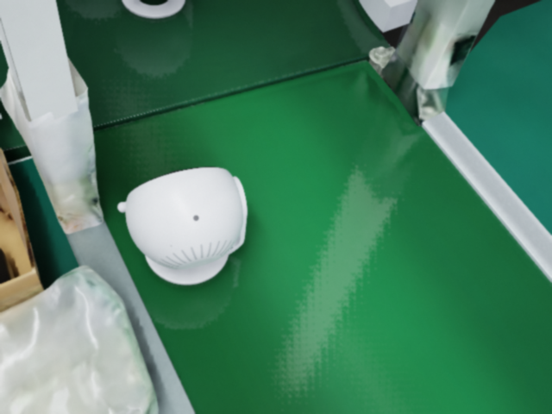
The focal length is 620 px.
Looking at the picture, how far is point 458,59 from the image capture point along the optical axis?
74.0 cm

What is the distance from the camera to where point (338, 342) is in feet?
1.993

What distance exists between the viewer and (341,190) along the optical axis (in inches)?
28.11

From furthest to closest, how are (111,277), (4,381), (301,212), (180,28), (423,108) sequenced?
(180,28), (423,108), (301,212), (111,277), (4,381)

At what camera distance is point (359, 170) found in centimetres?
73.4

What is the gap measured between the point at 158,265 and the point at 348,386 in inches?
8.72

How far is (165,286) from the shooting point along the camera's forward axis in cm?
61.9

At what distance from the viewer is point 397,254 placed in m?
0.673

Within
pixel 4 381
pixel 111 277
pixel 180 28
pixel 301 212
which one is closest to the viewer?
pixel 4 381

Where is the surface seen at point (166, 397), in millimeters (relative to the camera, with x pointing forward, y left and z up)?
(551, 97, -169)

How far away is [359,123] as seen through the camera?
0.776 m

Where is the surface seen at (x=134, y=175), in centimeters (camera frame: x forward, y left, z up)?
(69.0, 15.7, 3.5)

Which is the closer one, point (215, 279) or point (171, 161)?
point (215, 279)

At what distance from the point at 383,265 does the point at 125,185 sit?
0.295m

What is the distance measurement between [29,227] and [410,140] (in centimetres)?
45.4

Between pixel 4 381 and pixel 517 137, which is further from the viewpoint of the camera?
pixel 517 137

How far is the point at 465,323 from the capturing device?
2.089ft

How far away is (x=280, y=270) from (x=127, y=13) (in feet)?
1.424

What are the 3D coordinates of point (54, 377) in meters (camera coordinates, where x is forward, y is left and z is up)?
(0.485, 0.173, -0.133)

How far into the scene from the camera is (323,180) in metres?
0.719

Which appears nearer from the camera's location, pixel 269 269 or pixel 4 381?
pixel 4 381

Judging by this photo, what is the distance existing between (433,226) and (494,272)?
8.2 cm

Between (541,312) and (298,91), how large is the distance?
388 mm
